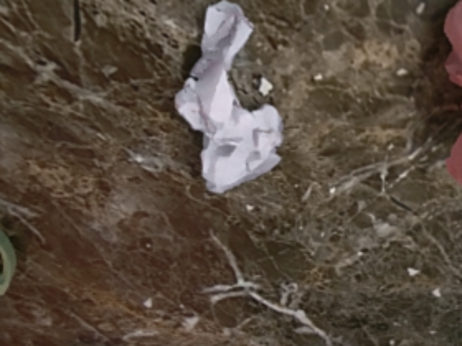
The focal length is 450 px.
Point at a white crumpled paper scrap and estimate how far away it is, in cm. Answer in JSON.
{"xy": [212, 104], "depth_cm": 17.4}
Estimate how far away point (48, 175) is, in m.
0.216
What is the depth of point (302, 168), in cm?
22.5
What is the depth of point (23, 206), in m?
0.225
